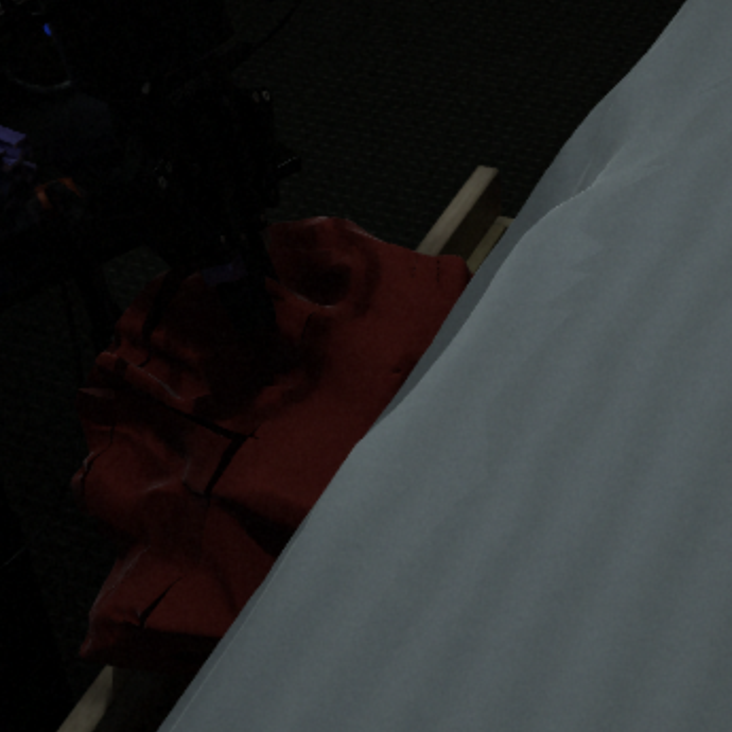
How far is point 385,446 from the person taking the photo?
405 millimetres

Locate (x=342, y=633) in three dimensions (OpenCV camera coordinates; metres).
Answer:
(-0.005, 0.058, 0.353)

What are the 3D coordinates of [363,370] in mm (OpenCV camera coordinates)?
(-1, 2, 746)

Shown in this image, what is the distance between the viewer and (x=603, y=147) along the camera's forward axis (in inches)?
21.26

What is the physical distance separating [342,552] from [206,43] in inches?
14.42

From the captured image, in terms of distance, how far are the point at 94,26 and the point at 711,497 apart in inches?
16.47

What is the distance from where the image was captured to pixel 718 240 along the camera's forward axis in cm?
42.5

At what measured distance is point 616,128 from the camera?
1.765ft

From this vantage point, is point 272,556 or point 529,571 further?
point 272,556

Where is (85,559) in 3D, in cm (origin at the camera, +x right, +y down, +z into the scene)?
(-34.2, 23.6, 200.7)

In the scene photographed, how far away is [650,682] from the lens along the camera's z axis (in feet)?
1.007

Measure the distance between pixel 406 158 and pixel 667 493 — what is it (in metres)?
2.345

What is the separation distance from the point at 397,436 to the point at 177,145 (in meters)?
0.325

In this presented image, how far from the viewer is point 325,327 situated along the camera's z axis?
0.748m

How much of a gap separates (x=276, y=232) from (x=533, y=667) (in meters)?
0.554

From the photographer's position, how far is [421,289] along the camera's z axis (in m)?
0.766

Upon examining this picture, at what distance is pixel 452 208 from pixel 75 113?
0.353m

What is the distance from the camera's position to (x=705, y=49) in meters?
0.548

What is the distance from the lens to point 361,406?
74.3 cm
